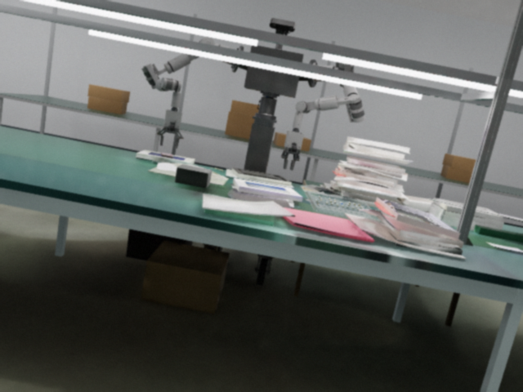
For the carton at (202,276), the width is 0.42 metres.
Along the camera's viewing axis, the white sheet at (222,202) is 1.83 metres out.
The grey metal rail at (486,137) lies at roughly 1.96 metres from the camera.
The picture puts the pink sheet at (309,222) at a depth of 1.79 metres.
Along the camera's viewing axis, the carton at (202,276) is 2.51 metres out.
